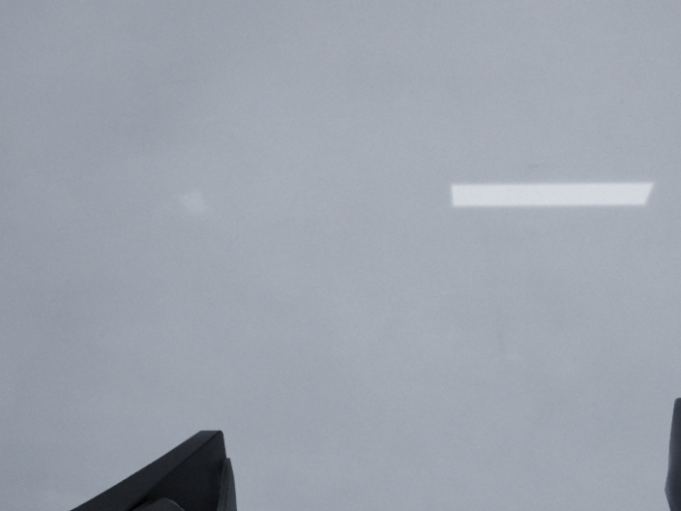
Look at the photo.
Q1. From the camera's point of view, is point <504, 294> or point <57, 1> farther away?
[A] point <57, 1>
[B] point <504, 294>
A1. A

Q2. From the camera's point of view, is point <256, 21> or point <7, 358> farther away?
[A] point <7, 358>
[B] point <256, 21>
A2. A

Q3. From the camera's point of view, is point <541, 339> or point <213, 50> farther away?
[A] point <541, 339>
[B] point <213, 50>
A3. B

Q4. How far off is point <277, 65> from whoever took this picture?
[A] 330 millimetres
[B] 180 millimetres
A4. A

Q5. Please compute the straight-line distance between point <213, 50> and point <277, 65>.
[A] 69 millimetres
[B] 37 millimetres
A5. B

